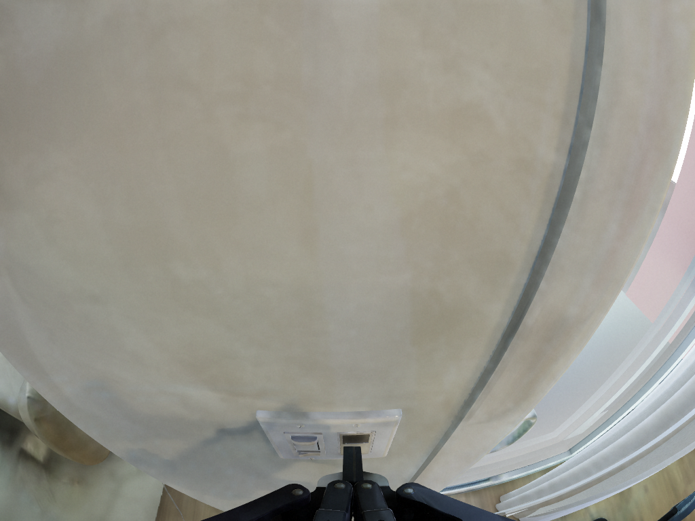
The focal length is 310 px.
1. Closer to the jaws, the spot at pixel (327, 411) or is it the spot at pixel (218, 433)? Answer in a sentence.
Between the spot at pixel (218, 433) and the spot at pixel (327, 411), the end-of-arm tool is nearest to the spot at pixel (327, 411).
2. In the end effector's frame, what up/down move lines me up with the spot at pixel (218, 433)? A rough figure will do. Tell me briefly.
It's 5 cm down in the gripper's frame.
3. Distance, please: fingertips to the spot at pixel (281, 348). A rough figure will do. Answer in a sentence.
Measured from the fingertips, the spot at pixel (281, 348) is 8 cm away.
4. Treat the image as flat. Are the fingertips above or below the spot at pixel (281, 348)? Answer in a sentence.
The fingertips appear below the spot at pixel (281, 348) in the image.
